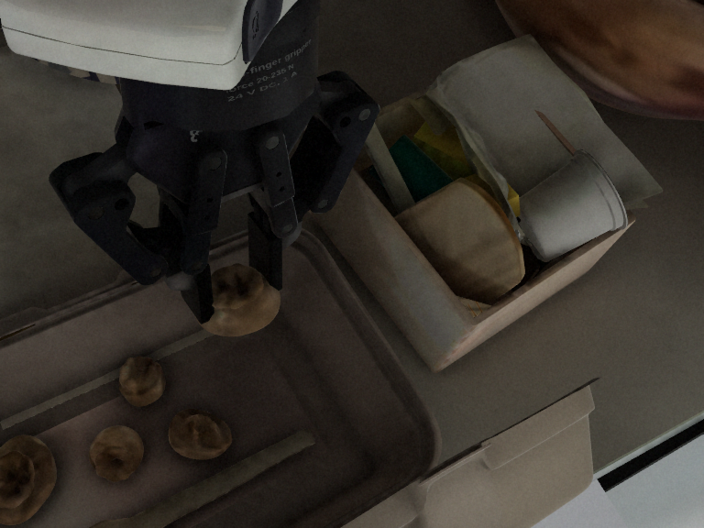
**Question:** I want to know how far the tissue at pixel (x=483, y=101) is from the camera. Measure in inches. Roughly is fine. Spell it out.
**Answer:** Twenty-one inches.

**Question:** Roughly how far is the small white container at pixel (x=583, y=182) from the tissue at pixel (x=483, y=101) in the actual scene in inches? Roughly is fine. Spell it out.
**Answer:** Three inches.

**Question:** How far is the small white container at pixel (x=583, y=182) from me, looking through this camera in inches? Roughly is fine. Spell it out.
**Answer:** Nineteen inches.

